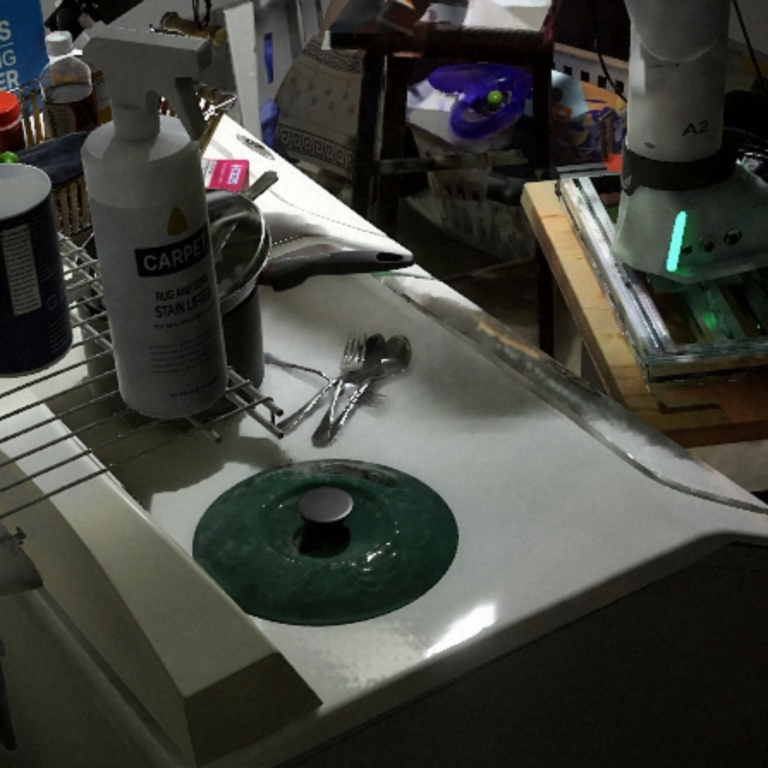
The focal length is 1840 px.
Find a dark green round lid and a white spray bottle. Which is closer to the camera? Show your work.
Dark green round lid: pixel (378, 559), depth ≈ 162.9 cm
White spray bottle: pixel (138, 188), depth ≈ 120.6 cm
Comparison: 120.6 < 162.9
Closer to the camera: white spray bottle
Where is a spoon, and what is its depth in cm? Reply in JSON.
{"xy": [392, 366], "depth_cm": 191.2}
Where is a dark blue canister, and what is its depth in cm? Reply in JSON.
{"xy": [19, 310], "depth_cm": 133.4}
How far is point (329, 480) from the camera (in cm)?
172.7
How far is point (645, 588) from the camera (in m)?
1.65
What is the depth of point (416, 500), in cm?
170.4
